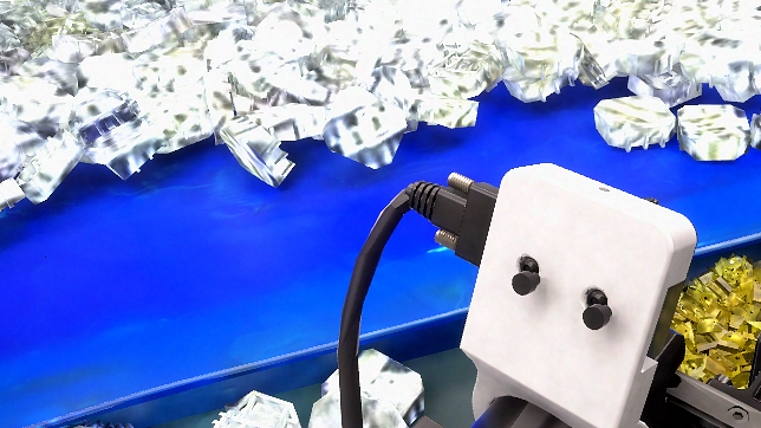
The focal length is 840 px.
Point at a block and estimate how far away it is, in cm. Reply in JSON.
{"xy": [270, 167], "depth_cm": 53.2}
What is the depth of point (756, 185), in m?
0.510
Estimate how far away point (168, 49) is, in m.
0.628
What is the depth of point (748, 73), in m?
0.552
